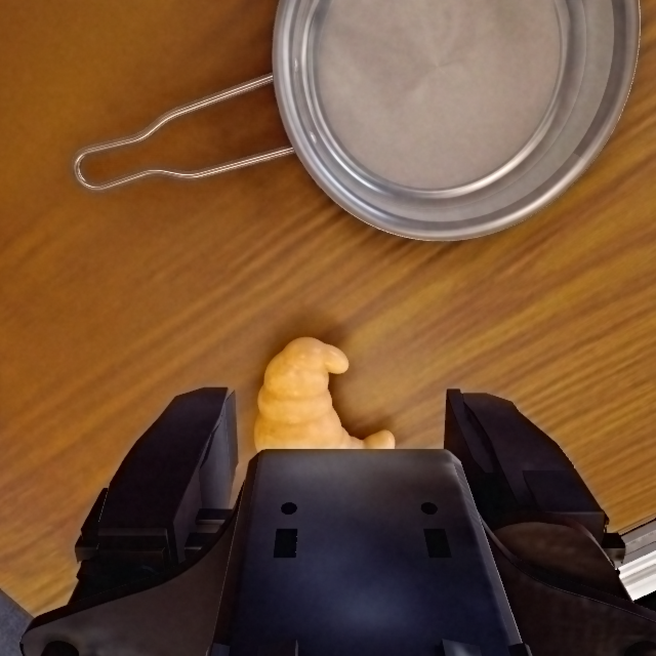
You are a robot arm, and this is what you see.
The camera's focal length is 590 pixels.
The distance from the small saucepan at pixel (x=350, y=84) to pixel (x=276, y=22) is 3.9 centimeters.
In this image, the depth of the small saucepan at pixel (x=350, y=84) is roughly 19.1 centimeters.
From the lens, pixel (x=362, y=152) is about 19.9 centimeters away.
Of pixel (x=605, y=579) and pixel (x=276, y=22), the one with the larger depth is pixel (x=276, y=22).
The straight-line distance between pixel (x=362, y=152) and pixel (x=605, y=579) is 14.8 centimeters.
